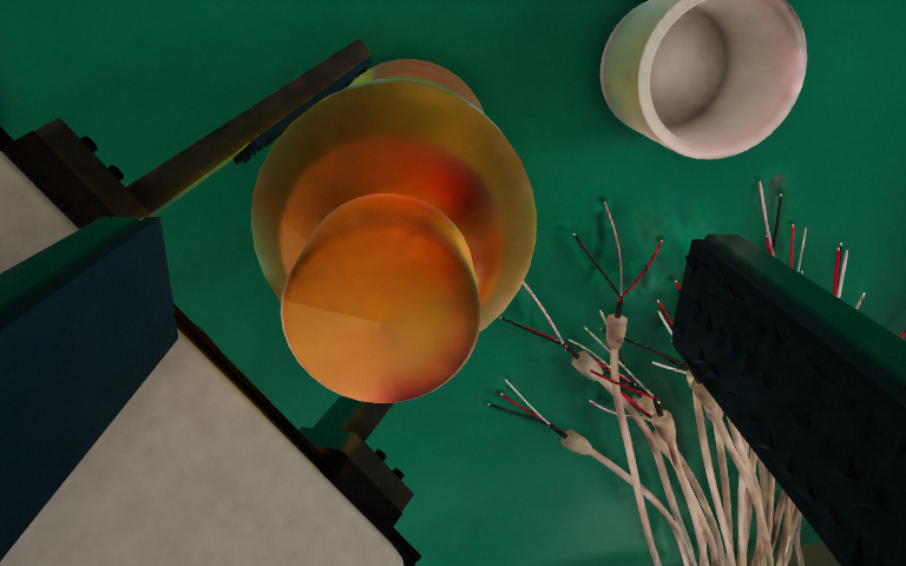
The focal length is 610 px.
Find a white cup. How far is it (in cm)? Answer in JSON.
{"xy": [665, 71], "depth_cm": 28.4}
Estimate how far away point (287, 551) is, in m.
0.145
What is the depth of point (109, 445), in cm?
12.6
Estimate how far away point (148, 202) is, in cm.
15.0
